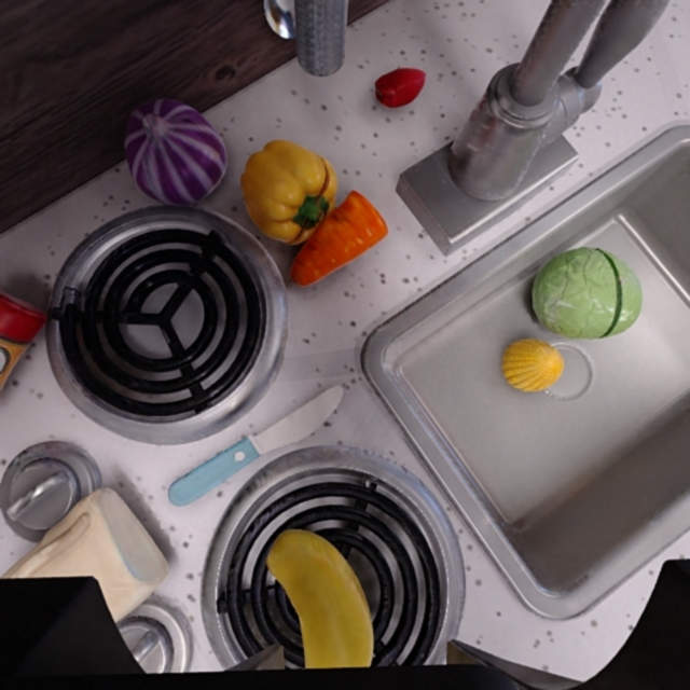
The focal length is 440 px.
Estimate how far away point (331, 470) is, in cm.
23.2
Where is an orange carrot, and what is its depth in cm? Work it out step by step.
Location: (307, 267)
Opposite edges: (297, 284), (375, 207)
Size in the image = sqrt((375 - 297)**2 + (284 - 207)**2) = 110 px
True size ~ 5.8 cm
Depth = focal length * true size / size in the image = 440 * 5.8 / 110 = 23.2 cm
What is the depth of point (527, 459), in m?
0.304
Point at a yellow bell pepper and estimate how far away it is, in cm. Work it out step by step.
Location: (290, 181)
Opposite edges: (250, 217), (317, 156)
Size in the image = sqrt((317 - 250)**2 + (217 - 156)**2) = 91 px
True size ~ 4.8 cm
Depth = focal length * true size / size in the image = 440 * 4.8 / 91 = 23.2 cm
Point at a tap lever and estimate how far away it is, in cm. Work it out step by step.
Location: (611, 36)
Opposite edges: (597, 22), (633, 49)
Size in the image = sqrt((633 - 597)**2 + (49 - 22)**2) = 45 px
True size ~ 2.0 cm
Depth = focal length * true size / size in the image = 440 * 2.0 / 45 = 19.6 cm
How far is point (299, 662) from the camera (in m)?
0.206
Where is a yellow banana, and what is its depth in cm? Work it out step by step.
Location: (335, 587)
Opposite edges: (295, 610), (361, 585)
Size in the image = sqrt((361 - 295)**2 + (610 - 585)**2) = 71 px
True size ~ 3.0 cm
Depth = focal length * true size / size in the image = 440 * 3.0 / 71 = 18.6 cm
